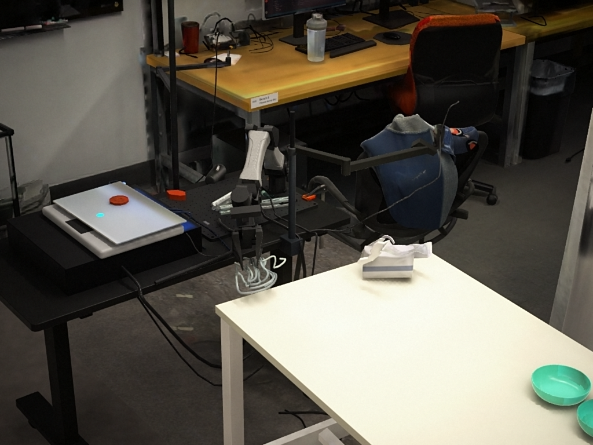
I'm trying to figure out if the silver laptop at (96,230) or the teal bowl at (548,386) is closer to the camera. Which?

the teal bowl

Measure how far the silver laptop at (96,230) and the spot at (160,68) are from each other. (in m)

0.90 metres

Estimate depth: the coiled grey cable at (247,284). (in m)

3.08 metres

Tell me how far into the scene the spot at (180,197) sits, measured from the camera. (in m)

3.70 metres

Tell me the distance between the teal bowl at (548,386) and the spot at (466,310). (in m)

0.42 metres

Looking from the camera, how much further away is the spot at (160,68) than the spot at (466,310), in m?

0.80 metres

What's the distance to the spot at (331,437) from the camera position, in m?

3.39 metres

Distance between the coiled grey cable at (247,284) and the spot at (180,197) please
(in m)

0.73 metres

